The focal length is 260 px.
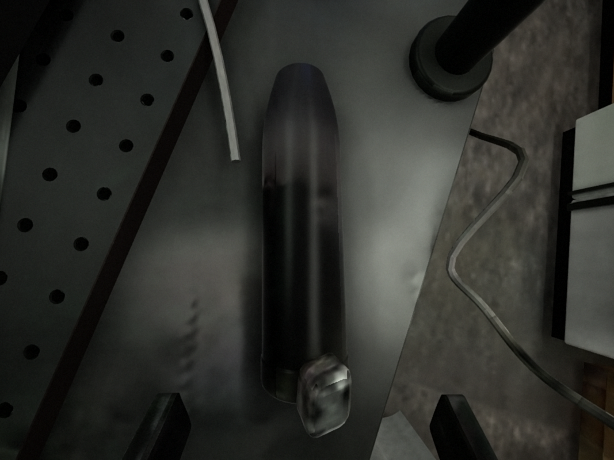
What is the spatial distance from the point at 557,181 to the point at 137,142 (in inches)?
58.69

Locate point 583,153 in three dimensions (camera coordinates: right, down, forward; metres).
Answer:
(1.031, -0.284, 0.956)

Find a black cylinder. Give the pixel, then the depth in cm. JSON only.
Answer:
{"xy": [320, 384], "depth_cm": 8.6}

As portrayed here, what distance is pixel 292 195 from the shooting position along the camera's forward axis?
0.357ft

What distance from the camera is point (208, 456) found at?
0.133 m

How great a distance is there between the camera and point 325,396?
85mm

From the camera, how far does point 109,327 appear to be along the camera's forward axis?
133mm

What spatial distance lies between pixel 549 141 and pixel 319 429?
1509 mm

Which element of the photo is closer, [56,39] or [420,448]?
[56,39]

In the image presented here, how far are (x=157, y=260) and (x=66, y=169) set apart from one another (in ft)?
0.191

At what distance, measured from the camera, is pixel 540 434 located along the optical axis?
96.1 centimetres

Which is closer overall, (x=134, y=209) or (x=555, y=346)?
(x=134, y=209)

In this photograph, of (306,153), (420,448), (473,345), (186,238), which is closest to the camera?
(306,153)

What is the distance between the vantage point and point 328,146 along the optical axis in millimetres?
115

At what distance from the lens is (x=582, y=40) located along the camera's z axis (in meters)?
1.162

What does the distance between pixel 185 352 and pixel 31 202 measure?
0.330 feet

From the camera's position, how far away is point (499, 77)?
3.609 feet

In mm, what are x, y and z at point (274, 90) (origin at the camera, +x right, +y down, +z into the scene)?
(-15, -66, 122)
